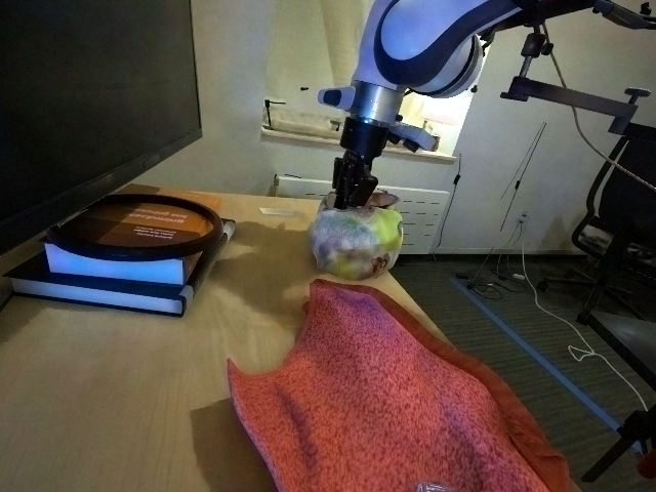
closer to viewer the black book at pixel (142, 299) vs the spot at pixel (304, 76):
The black book at pixel (142, 299)
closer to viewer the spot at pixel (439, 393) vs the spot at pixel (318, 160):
The spot at pixel (439, 393)
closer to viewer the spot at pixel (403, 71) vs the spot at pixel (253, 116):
The spot at pixel (403, 71)
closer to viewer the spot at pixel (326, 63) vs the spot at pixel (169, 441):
The spot at pixel (169, 441)
